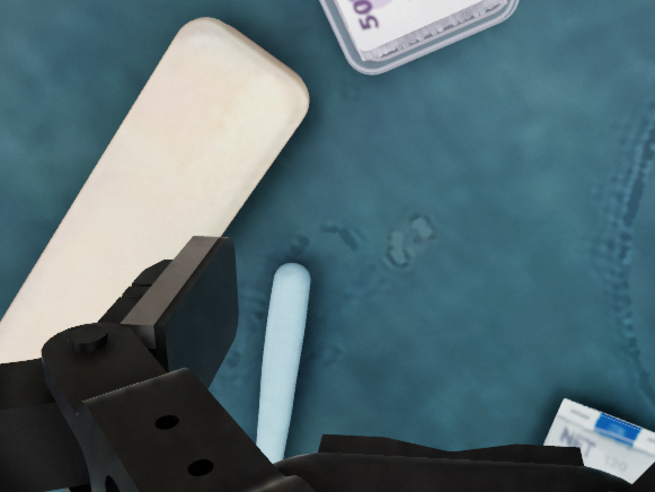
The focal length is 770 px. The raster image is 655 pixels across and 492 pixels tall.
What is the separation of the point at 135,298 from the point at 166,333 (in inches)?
0.73

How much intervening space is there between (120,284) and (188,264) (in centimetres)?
18.3

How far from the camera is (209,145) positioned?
0.930ft

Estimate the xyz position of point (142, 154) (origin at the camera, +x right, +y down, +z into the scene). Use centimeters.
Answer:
(-6.6, -3.4, 28.9)

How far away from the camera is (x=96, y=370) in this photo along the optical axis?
0.349 ft

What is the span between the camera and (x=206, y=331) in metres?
0.14

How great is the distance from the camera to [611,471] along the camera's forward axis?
32.1cm

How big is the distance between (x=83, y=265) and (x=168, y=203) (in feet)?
0.14

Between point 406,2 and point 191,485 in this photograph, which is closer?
point 191,485

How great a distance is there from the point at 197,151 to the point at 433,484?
0.713ft

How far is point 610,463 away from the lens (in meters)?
0.32

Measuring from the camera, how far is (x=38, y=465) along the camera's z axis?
0.11m

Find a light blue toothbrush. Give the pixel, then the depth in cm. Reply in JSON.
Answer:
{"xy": [276, 340], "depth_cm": 33.0}

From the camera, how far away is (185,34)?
0.882 ft

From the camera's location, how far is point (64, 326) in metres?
0.32

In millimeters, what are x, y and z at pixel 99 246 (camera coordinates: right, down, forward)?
(-85, -1, 307)
